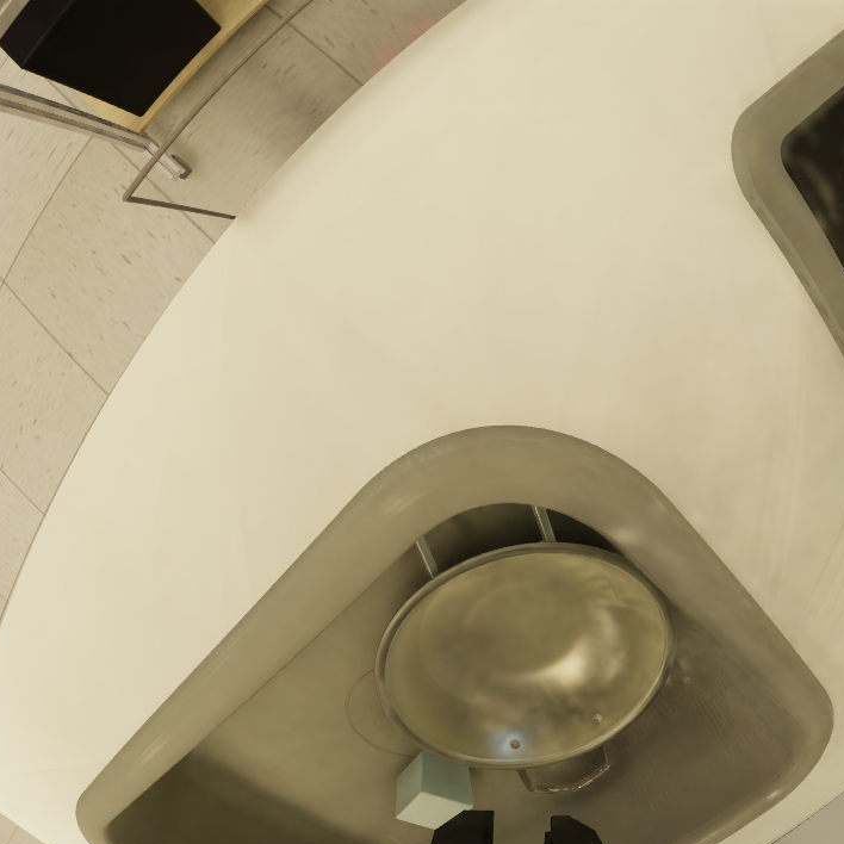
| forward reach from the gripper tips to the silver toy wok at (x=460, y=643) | 8.6 centimeters |
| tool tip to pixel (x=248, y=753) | 15.8 centimeters |
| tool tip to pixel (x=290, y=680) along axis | 8.5 centimeters |
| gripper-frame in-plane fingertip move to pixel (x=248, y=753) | left: 11.3 centimeters, down: 6.2 centimeters |
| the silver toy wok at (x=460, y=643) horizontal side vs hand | left |
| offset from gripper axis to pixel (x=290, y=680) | left: 8.2 centimeters, down: 1.3 centimeters |
